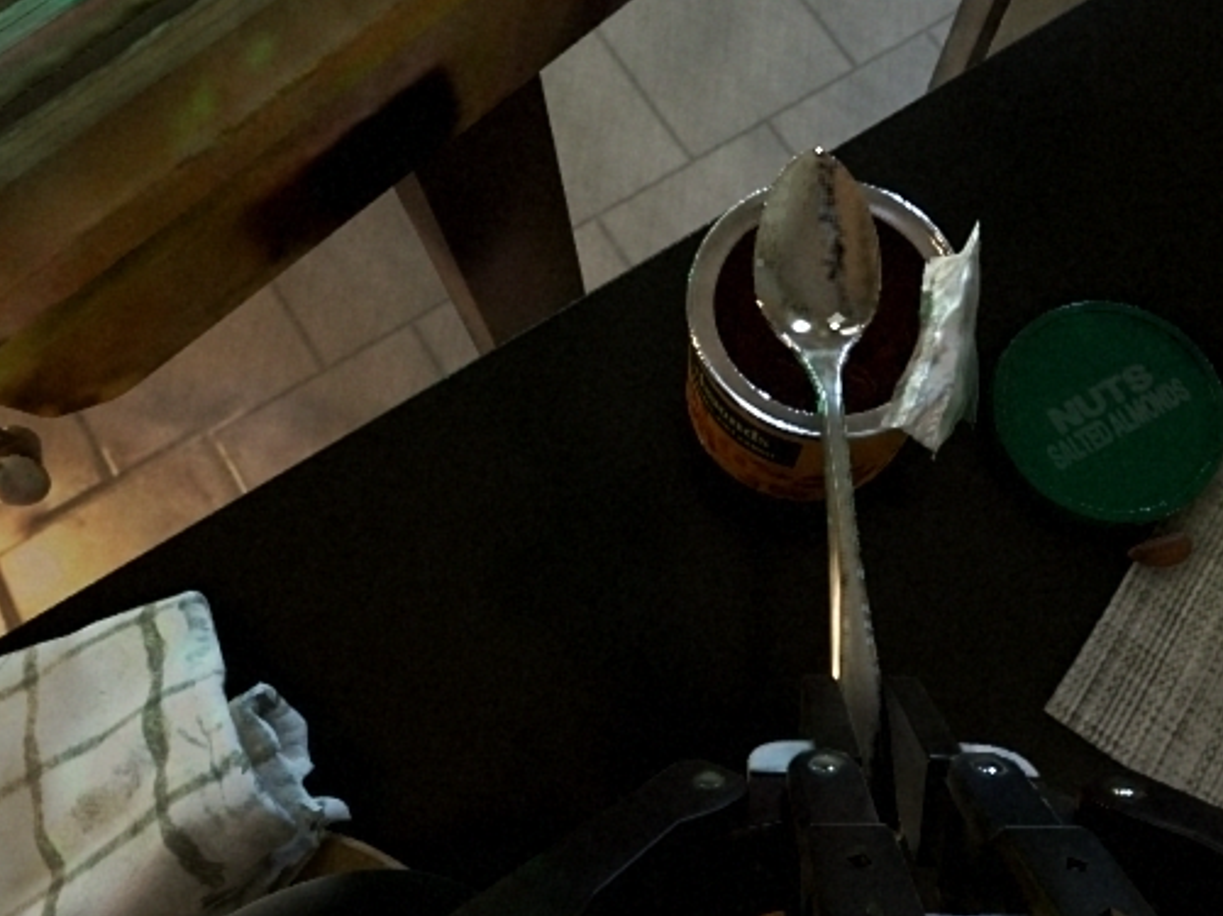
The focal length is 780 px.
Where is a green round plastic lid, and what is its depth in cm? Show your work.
Location: (1082, 426)
Edges: (1021, 329), (1192, 500)
Size in pixels = √((1192 − 1021)² + (500 − 329)²) = 242 px
True size ≈ 8.7 cm
Depth = focal length × true size ÷ size in pixels = 780 × 8.7 ÷ 242 = 28.0 cm
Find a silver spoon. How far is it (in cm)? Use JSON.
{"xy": [831, 211], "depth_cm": 21.0}
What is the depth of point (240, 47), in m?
0.333
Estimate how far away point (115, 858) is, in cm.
21.4
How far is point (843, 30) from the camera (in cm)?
122.1
